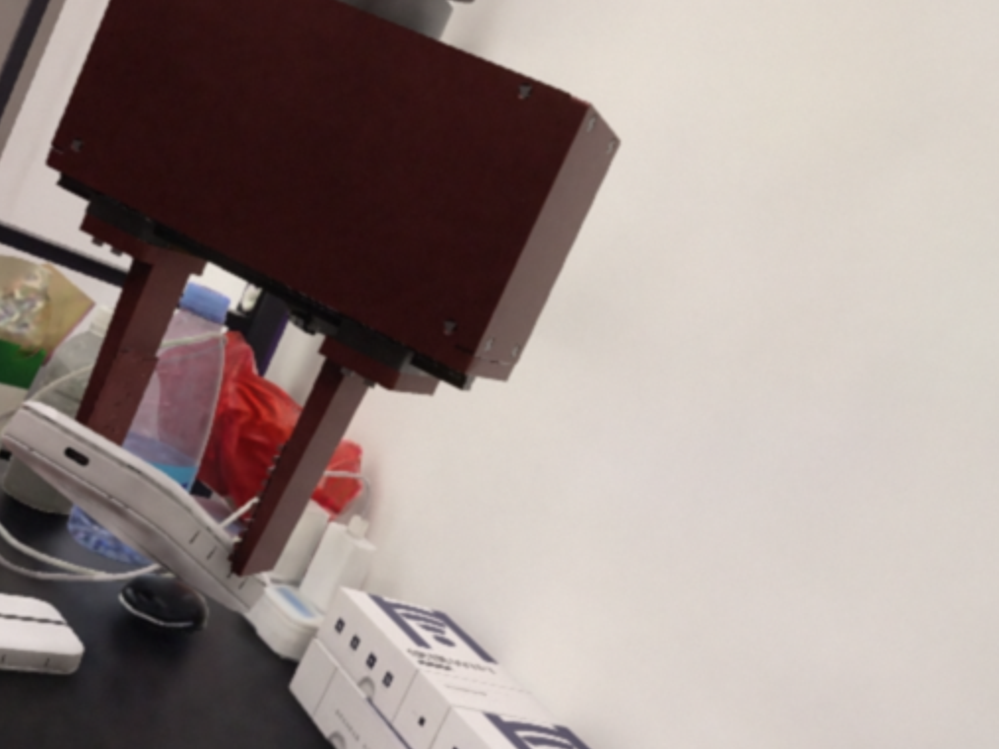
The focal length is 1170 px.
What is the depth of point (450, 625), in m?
0.75
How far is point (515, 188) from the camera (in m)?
0.33
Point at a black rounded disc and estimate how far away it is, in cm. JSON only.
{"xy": [148, 596], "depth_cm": 71.2}
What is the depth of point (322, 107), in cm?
34.5
